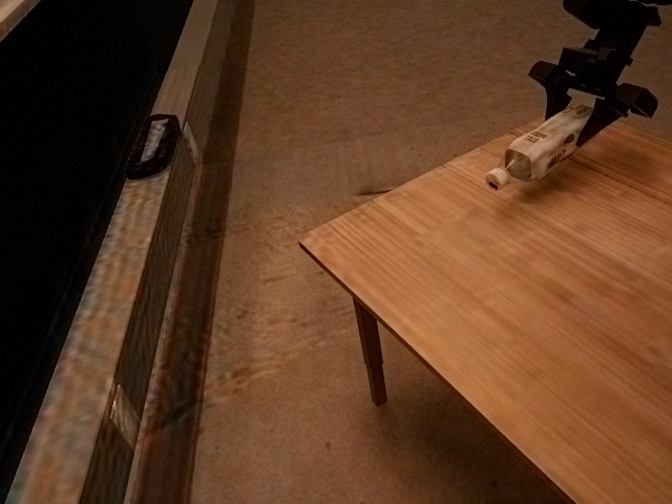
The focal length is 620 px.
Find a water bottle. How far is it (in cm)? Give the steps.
Position in the image: (552, 142)
Edges: (537, 127), (561, 162)
Size in the image = √((561 - 537)² + (162 - 127)²) = 42 px
True size ≈ 6.4 cm
Distance from the camera = focal length · true size / size in the image = 620 · 6.4 / 42 = 94.5 cm
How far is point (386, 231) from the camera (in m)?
0.972
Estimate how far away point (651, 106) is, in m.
0.879
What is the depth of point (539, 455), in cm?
64.3
